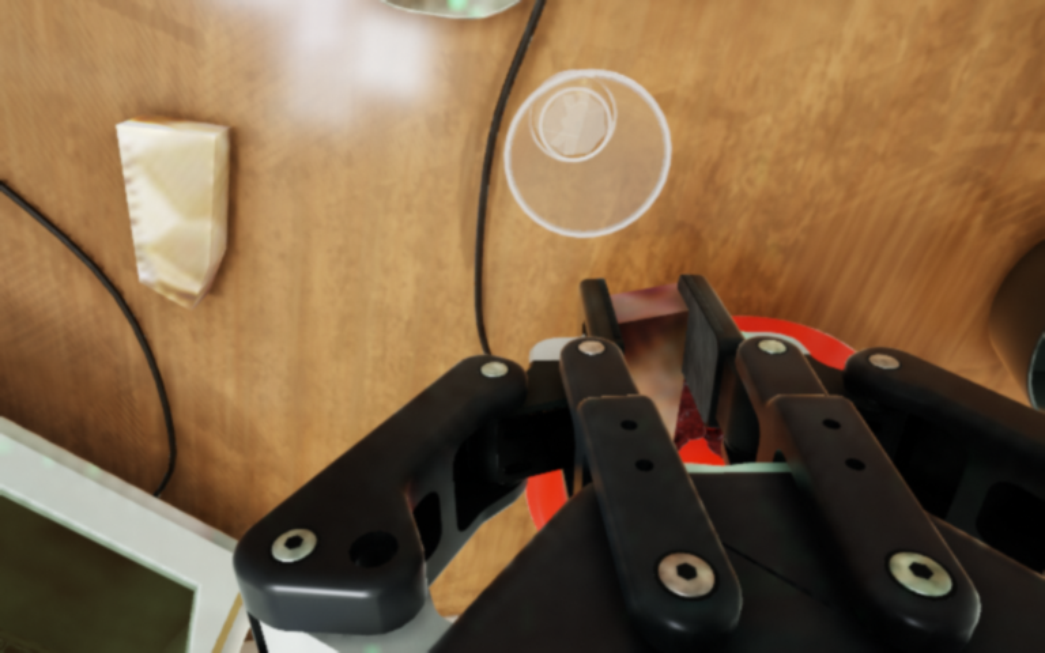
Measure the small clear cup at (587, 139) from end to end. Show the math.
Real size ≈ 4.7 cm
Edges: (587, 69), (587, 238)
Size in the image = 238 - 69 = 169 px
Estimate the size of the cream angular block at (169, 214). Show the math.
Real size ≈ 6.6 cm
Edges: (166, 296), (173, 118)
Size in the image = √((173 - 166)² + (296 - 118)²) = 178 px
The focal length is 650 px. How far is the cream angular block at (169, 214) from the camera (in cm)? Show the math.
Distance from the camera = focal length · real size / size in the image = 650 · 6.6 / 178 = 24.1 cm
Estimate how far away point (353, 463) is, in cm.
9.4
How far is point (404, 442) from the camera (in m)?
0.10
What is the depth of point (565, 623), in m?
0.07
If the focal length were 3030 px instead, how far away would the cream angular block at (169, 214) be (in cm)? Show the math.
Distance from the camera = focal length · real size / size in the image = 3030 · 6.6 / 178 = 112.3 cm
